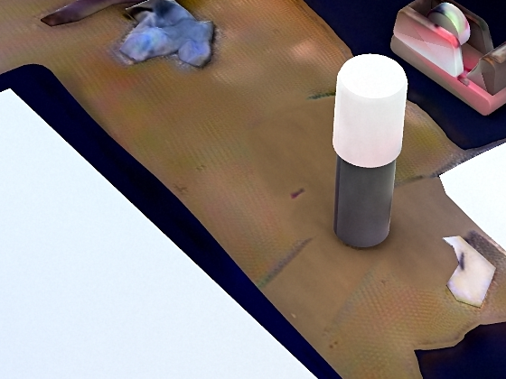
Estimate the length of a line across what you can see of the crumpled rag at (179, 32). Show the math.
Real span ~ 8.4 cm
Edges: (134, 28), (212, 36)
Span in pixels = sqrt((212 - 134)**2 + (36 - 28)**2) = 78 px
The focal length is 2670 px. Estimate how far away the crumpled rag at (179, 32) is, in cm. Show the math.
Depth = focal length * real span / span in pixels = 2670 * 8.4 / 78 = 287.5 cm
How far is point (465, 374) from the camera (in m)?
2.518
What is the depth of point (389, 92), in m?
2.505
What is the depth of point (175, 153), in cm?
273.5
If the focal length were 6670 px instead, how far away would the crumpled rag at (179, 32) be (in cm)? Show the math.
Depth = focal length * real span / span in pixels = 6670 * 8.4 / 78 = 718.3 cm
